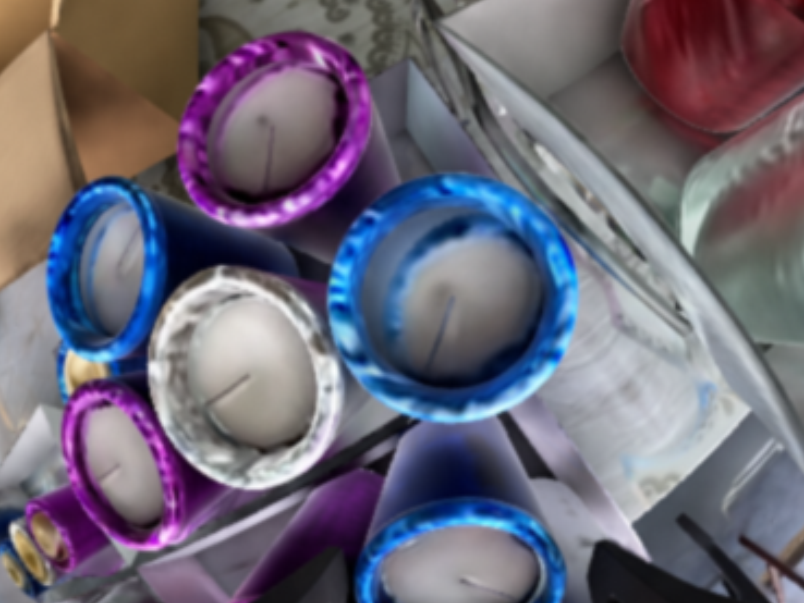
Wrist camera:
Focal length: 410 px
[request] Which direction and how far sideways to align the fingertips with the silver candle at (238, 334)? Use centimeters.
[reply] Left: 5.7 cm
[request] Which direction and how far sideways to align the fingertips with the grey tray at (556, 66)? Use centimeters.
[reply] Right: 2.0 cm
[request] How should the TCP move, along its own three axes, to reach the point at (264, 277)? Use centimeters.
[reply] Left: 4.4 cm, then up: 7.0 cm, then forward: 0.7 cm
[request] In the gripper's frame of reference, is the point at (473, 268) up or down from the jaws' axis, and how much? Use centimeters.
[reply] Up: 7.1 cm
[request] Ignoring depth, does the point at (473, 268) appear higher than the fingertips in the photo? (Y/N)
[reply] Y
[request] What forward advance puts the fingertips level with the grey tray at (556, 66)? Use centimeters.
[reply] Around 1.7 cm
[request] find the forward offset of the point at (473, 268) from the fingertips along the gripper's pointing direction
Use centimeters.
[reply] Around 1.6 cm
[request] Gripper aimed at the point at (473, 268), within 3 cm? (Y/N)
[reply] N
